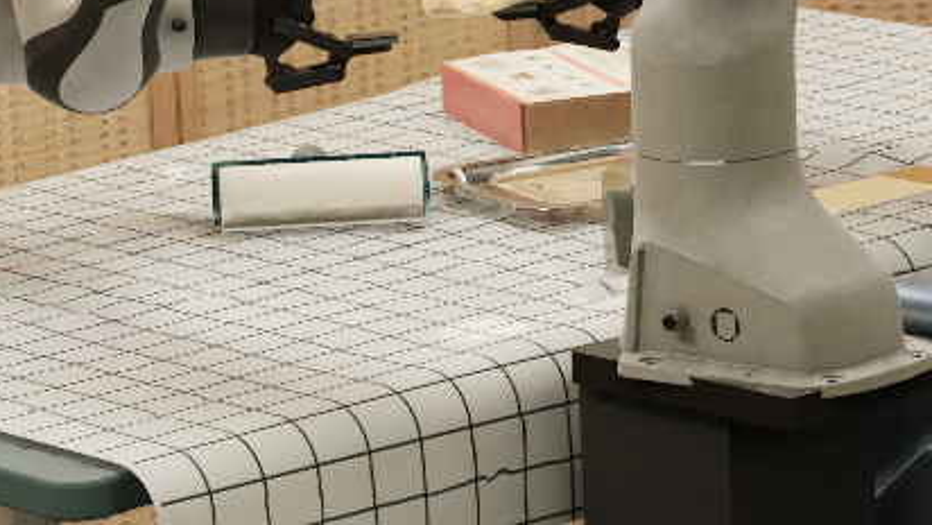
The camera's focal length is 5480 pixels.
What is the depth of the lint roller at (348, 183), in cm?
418.6
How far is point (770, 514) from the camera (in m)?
3.653
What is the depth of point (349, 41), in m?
4.228
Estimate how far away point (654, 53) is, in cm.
363.1
